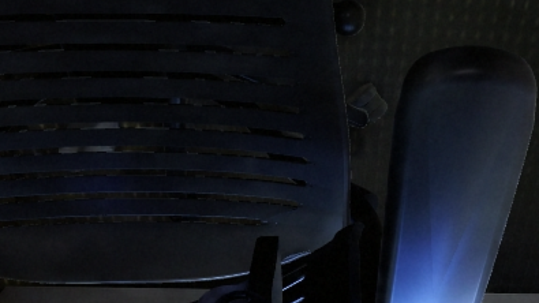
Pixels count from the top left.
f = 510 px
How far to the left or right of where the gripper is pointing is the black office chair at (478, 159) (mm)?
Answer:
Right by 31 mm.
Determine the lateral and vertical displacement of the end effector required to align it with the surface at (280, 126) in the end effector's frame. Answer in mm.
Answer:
Left by 65 mm and down by 26 mm.
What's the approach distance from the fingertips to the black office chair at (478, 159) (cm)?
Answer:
3.3 cm.
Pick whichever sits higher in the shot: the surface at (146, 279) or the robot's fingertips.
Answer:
The robot's fingertips.
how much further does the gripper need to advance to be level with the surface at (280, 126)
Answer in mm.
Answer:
326 mm.
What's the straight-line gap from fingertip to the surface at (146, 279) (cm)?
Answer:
43.4 cm.
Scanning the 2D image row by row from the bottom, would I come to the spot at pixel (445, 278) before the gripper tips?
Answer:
Yes.
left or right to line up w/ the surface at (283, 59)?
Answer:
Left.
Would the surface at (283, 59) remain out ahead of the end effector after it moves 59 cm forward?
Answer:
No.
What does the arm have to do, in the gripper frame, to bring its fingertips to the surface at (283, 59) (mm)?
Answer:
Left by 59 mm, up by 35 mm and forward by 314 mm.
